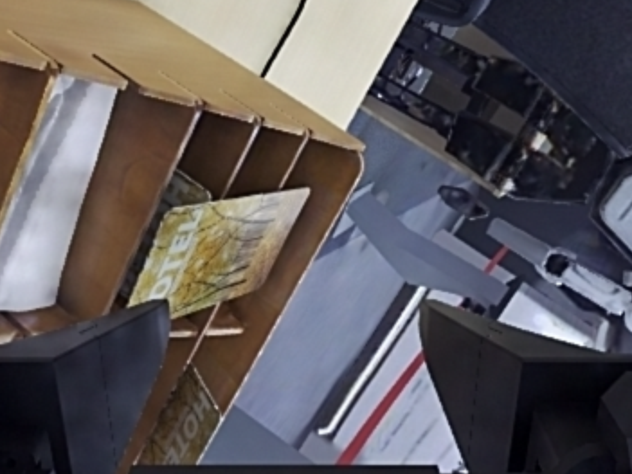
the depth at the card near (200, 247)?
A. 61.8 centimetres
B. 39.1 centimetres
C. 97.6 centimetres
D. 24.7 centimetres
D.
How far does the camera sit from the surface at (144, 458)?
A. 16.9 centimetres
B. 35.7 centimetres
B.
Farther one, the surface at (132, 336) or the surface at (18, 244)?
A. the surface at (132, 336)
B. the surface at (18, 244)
B.
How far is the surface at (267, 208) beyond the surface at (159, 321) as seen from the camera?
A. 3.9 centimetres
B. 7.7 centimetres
B.
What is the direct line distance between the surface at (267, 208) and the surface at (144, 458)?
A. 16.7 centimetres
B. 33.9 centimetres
A.
